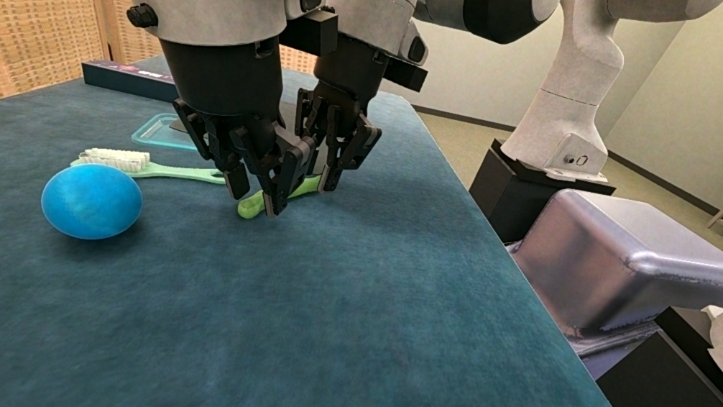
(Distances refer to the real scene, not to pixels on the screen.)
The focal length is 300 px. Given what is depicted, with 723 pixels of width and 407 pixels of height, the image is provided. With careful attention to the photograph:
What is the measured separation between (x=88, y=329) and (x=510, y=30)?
411 mm

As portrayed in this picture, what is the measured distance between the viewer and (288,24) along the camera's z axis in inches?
9.16

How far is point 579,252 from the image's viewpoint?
47.3cm

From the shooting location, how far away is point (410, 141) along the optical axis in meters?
0.65

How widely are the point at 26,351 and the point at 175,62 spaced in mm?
194

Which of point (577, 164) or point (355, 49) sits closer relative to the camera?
point (355, 49)

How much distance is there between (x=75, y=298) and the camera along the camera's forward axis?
0.21m

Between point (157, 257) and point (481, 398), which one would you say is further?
point (157, 257)

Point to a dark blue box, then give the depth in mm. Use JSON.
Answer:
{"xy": [152, 83], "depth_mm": 515}

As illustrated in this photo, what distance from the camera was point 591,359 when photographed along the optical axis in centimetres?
45.5

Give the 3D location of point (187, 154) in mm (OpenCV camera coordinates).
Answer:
(-234, -65, 399)

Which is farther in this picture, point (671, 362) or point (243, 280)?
point (671, 362)

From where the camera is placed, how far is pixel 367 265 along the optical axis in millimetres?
300

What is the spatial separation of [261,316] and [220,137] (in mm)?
150

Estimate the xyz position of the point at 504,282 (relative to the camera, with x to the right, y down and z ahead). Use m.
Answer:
(0.154, 0.086, 0.325)

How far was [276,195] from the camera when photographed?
0.28m

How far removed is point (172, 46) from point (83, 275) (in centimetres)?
18.3

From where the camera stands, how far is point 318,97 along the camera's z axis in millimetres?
343

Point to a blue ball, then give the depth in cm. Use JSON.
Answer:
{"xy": [116, 202], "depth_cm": 23.3}
